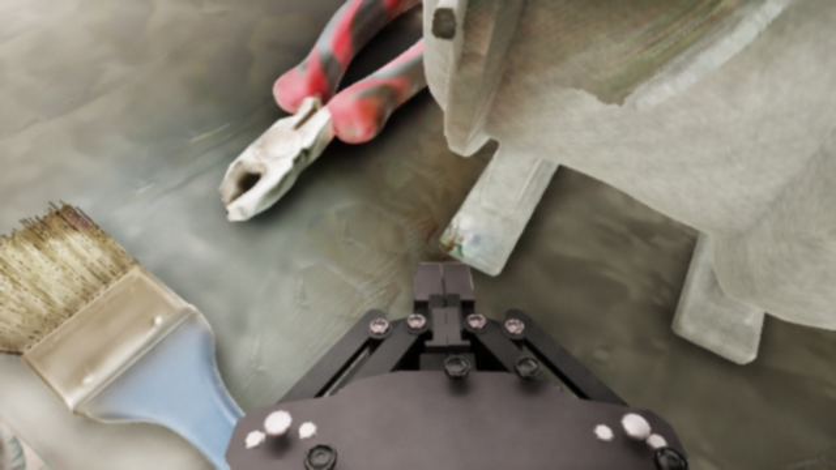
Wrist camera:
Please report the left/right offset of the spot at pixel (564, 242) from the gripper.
The lateral shift required before the jaws line up with the spot at pixel (564, 242) is 5.2 centimeters right.

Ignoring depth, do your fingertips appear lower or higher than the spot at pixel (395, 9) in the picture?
The fingertips are lower in the picture.

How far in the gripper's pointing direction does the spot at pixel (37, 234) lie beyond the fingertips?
Ignoring sideways offset, the spot at pixel (37, 234) is ahead of the fingertips along the gripper's axis by 1.7 centimeters.

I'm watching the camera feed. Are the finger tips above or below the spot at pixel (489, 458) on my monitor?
The finger tips appear above the spot at pixel (489, 458) in the picture.

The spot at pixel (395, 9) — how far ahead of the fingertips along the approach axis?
Counting only the direction the gripper points, the spot at pixel (395, 9) is ahead of the jaw tips by 15.6 centimeters.

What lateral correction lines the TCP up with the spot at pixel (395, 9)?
The lateral move that lines the hand up with the spot at pixel (395, 9) is 2.0 centimeters left.

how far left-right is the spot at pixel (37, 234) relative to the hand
The left/right displacement of the spot at pixel (37, 234) relative to the tool tip is 14.7 centimeters left.

